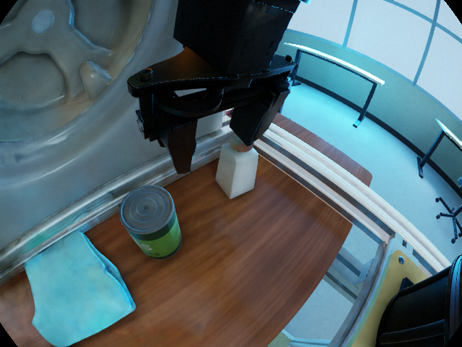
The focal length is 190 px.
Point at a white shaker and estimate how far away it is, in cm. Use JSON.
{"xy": [235, 183], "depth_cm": 20.6}
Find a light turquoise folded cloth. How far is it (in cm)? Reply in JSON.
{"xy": [66, 293], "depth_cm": 10.4}
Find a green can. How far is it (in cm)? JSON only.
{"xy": [147, 214], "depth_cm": 12.9}
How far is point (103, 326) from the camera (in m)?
0.096
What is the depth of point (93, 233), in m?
0.163
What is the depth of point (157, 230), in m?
0.122
